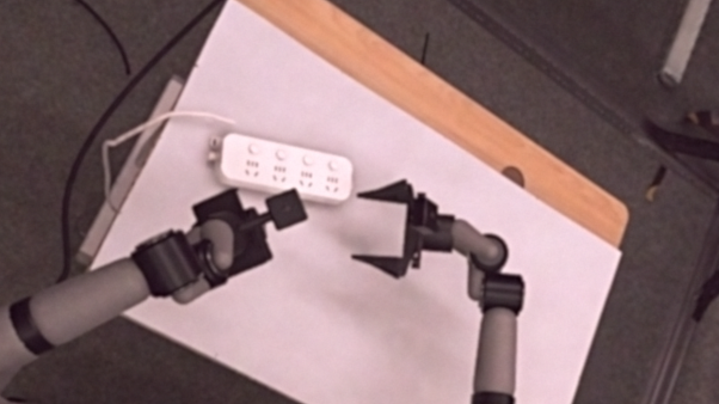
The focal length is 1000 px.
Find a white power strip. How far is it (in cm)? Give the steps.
Location: (263, 169)
Edge pixels: (207, 154), (352, 183)
Size in pixels = √((352 - 207)² + (183 - 154)²) = 148 px
Real size ≈ 22.1 cm
Depth = focal length · real size / size in pixels = 1000 · 22.1 / 148 = 149.3 cm
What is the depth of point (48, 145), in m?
1.965
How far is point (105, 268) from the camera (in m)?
1.080
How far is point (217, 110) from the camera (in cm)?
146.1
